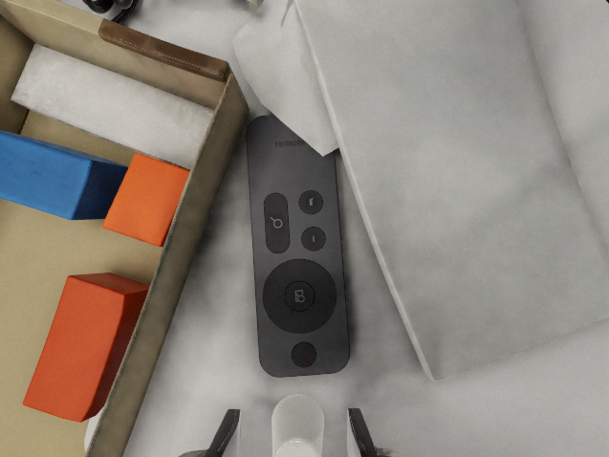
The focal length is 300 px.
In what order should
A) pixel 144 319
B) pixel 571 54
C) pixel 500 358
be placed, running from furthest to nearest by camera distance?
pixel 571 54
pixel 500 358
pixel 144 319

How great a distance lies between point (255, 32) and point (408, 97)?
9.4 centimetres

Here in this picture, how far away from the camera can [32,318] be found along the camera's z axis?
0.165 meters

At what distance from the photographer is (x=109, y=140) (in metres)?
0.159

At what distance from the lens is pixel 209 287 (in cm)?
16.9

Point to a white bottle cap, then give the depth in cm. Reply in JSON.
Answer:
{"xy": [294, 429], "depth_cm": 13.7}

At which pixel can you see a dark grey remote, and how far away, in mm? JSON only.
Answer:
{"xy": [303, 248], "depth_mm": 163}

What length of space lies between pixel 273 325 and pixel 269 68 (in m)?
0.139

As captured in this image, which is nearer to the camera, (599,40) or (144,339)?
(144,339)

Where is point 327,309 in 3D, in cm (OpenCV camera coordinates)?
(1.2, 4.3, 16.0)

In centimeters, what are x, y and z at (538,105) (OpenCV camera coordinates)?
(12.8, -6.7, 16.7)

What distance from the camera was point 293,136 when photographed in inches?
6.57

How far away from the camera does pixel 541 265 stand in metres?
0.160

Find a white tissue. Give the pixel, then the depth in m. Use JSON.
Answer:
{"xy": [288, 85], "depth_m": 0.165}

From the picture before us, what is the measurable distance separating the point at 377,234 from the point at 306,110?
0.251 ft

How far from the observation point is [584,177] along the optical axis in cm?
17.4

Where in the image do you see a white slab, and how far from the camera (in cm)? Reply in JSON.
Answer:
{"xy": [440, 82], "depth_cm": 16.1}

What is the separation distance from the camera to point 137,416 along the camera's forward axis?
164mm

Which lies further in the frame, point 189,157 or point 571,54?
point 571,54

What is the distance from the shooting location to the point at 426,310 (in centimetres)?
15.7

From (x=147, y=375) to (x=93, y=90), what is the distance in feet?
0.499
